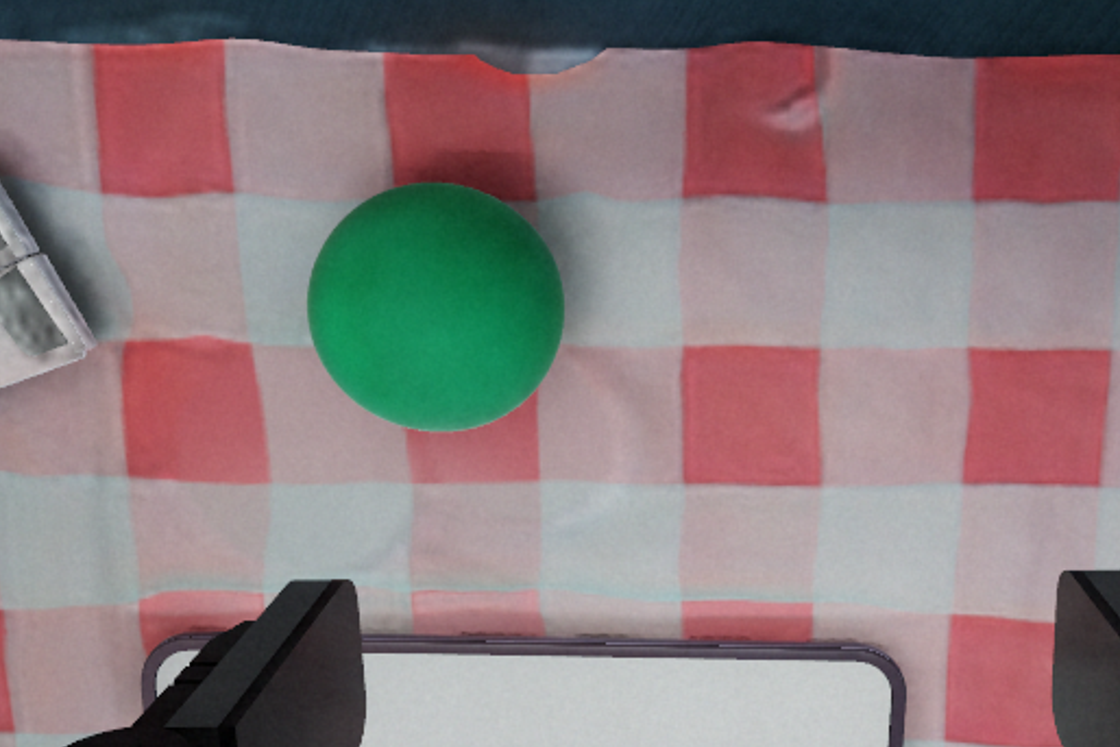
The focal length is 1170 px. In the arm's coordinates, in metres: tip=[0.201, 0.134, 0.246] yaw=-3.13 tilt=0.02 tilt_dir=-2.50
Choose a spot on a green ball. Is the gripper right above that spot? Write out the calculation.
Green ball: pixel (406, 319)
Going straight down, the gripper lands at: (693, 347)
Offset right in the picture ≈ -0.067 m
Offset up in the picture ≈ 0.020 m
Picture right, in the arm's axes = (cos(yaw), sin(yaw)) = (cos(-3.13), sin(-3.13)) = (-1.000, -0.012)
Picture up, in the arm's axes = (-sin(yaw), cos(yaw)) = (0.012, -1.000)
Move = offset right * picture right + offset up * picture up = -0.067 * (-1.000, -0.012) + 0.020 * (0.012, -1.000) = (0.067, -0.019) m
New position = tip + move = (0.201, 0.134) + (0.067, -0.019) = (0.268, 0.115) m
Length of the move = sqrt(0.067^2 + (-0.019)^2) = 0.070 m
Lined up (within 0.02 m)? 0.070 >= 0.02, so no
